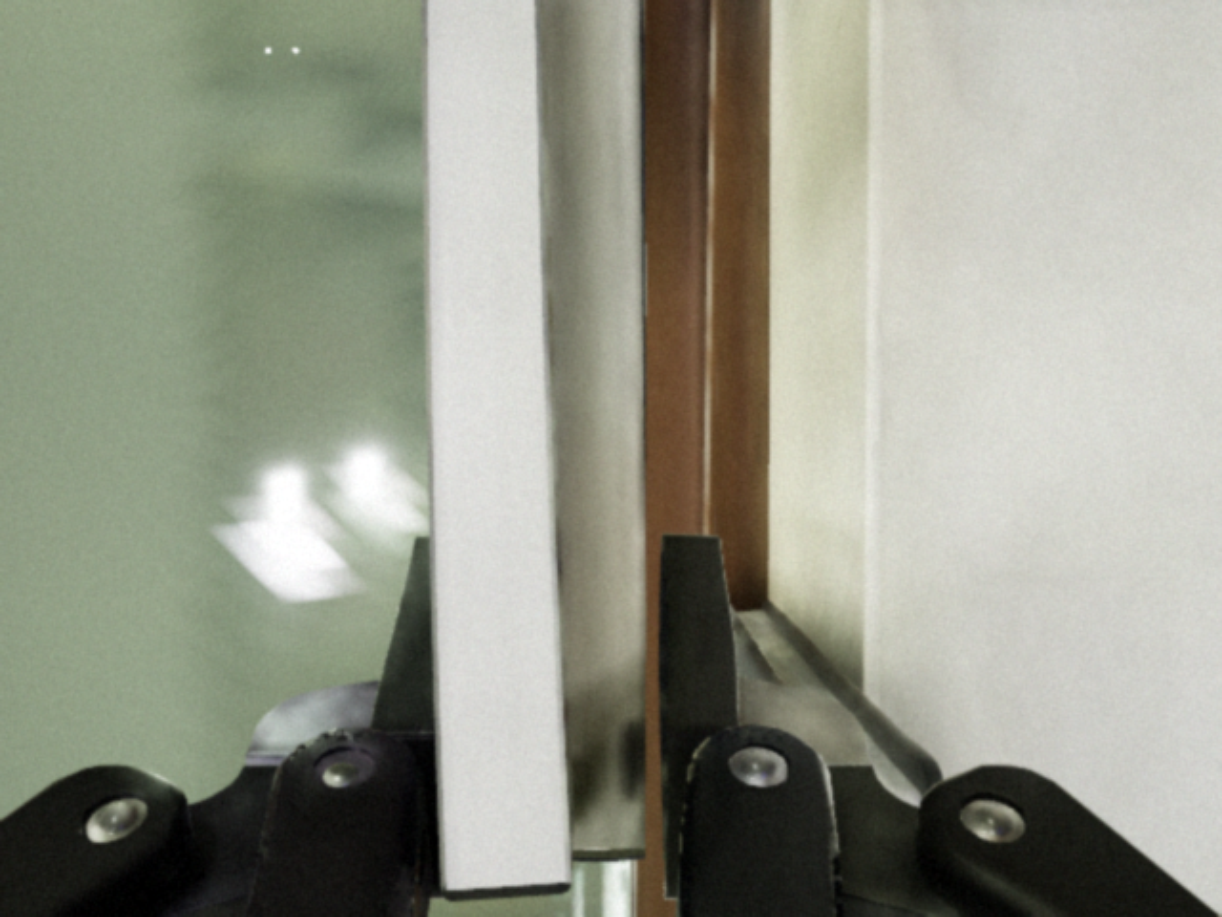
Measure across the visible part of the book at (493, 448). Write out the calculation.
Physical size: about 1.1 cm
Edge pixels: (427, 451), (557, 446)
Apparent size = sqrt((557 - 427)^2 + (451 - 446)^2) = 130 px
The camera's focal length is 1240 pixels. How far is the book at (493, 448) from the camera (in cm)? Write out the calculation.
Depth = focal length * physical size / apparent size = 1240 * 1.1 / 130 = 10.5 cm
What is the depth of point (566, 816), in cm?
9.8
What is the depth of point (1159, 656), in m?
0.26
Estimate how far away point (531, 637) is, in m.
0.10
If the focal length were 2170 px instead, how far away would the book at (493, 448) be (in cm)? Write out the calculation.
Depth = focal length * physical size / apparent size = 2170 * 1.1 / 130 = 18.4 cm
